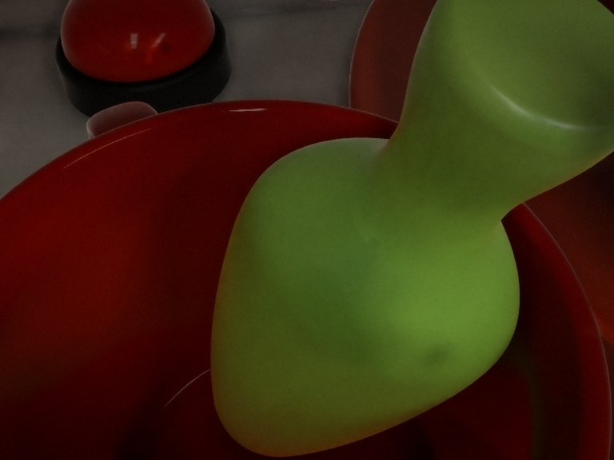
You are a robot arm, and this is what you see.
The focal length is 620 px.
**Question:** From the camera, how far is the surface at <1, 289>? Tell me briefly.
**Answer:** Somewhere near 9cm.

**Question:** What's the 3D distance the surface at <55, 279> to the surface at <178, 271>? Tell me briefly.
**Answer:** approx 3cm

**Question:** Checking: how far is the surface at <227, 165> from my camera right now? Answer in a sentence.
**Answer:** It's about 11cm away.

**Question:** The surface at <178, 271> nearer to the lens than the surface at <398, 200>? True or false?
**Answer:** false

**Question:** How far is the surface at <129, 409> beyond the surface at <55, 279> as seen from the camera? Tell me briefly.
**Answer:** About 4cm further away.

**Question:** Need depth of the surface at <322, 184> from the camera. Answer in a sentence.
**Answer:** It's 8cm away.

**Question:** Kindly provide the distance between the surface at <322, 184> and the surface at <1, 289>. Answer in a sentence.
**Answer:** It comes to 5cm.

